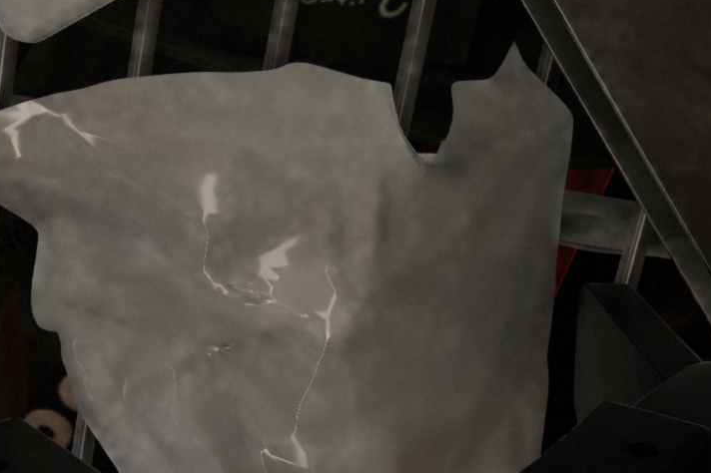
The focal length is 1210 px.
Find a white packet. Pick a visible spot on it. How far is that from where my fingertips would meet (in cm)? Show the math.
Where the fingertips would meet: at (301, 320), depth ~ 20.0 cm
White packet: at (257, 327), depth ~ 15.5 cm
Forward = object depth - fingertip depth = 15.5 - 20.0 = -4.5 cm
Right of the fingertips ~ -0.7 cm
Down from the fingertips ~ -0.5 cm
Total distance = sqrt(forward**2 + right**2 + down**2) = sqrt((-4.5)**2 + (-0.7)**2 + (-0.5)**2) = 4.6 cm
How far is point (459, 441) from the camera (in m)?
0.17
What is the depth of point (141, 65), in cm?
17.9
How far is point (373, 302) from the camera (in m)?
0.15
